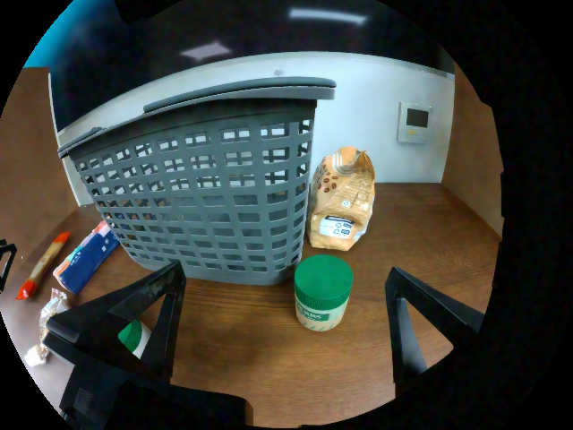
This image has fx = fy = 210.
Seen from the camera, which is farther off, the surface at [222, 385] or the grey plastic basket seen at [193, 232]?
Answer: grey plastic basket seen at [193, 232]
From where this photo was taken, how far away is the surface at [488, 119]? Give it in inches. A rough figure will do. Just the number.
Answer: 13
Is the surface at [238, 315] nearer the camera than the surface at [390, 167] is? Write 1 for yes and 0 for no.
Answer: 1
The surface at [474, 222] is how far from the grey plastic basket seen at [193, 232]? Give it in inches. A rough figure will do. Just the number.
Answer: 28
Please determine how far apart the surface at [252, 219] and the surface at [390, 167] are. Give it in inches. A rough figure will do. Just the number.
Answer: 18
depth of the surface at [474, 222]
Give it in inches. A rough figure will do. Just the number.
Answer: 16
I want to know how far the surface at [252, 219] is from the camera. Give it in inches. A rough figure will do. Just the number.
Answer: 17
